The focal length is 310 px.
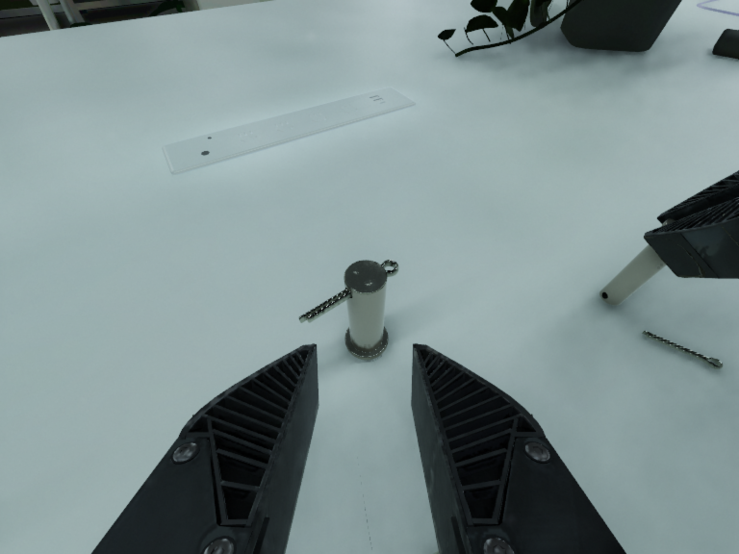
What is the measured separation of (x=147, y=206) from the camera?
10.53 inches

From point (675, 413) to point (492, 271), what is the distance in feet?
0.40

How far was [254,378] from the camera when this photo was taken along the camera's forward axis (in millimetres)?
89

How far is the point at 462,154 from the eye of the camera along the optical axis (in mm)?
318

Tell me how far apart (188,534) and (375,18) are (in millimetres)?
817

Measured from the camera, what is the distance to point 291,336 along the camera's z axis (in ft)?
0.63

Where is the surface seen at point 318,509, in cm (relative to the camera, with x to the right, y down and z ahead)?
(-2.3, 10.5, 13.9)

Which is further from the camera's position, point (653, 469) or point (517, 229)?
point (517, 229)

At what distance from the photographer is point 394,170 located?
0.30 metres

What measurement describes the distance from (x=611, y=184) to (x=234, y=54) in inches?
22.38

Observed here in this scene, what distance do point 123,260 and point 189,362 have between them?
111 mm

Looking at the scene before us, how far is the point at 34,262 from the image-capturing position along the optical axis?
0.23 meters

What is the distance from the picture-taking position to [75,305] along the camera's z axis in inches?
8.08

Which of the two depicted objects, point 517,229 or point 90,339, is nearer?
point 90,339

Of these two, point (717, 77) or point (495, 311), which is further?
point (717, 77)

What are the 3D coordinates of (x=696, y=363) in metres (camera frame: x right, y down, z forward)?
(0.193, 0.051, 0.181)

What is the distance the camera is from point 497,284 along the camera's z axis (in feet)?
0.71
